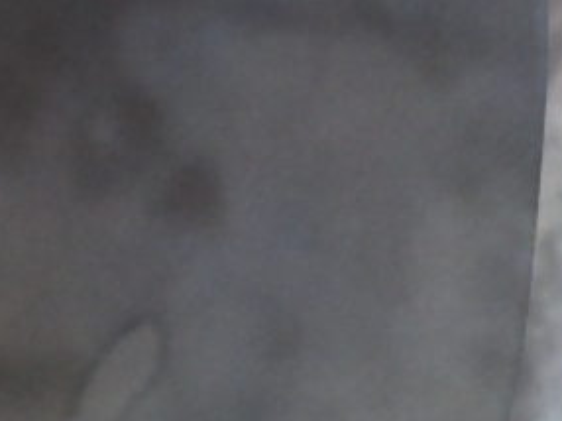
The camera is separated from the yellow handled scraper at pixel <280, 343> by 16.6 centimeters.
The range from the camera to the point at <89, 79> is 16.0 centimeters.
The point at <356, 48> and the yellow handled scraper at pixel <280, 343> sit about 3.4 centimeters from each other.
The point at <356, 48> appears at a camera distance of 16.4 centimeters.
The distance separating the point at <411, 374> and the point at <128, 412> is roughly 3.3 centimeters.
